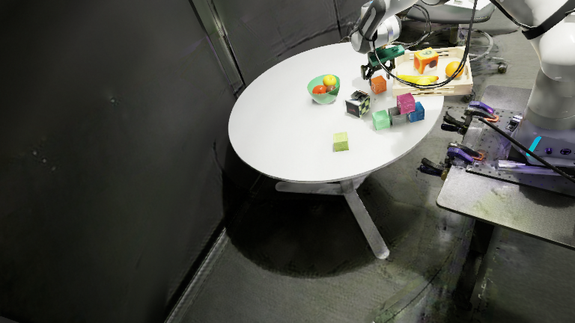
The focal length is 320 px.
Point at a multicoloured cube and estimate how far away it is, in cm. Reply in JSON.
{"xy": [426, 57], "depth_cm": 140.6}
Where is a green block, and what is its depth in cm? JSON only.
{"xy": [381, 122], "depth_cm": 127.7}
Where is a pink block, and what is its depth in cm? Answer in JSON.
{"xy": [406, 106], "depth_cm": 122.9}
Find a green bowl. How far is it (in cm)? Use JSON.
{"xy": [329, 97], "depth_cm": 145.0}
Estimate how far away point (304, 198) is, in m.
2.102
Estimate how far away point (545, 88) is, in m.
0.799
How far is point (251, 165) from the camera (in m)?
1.364
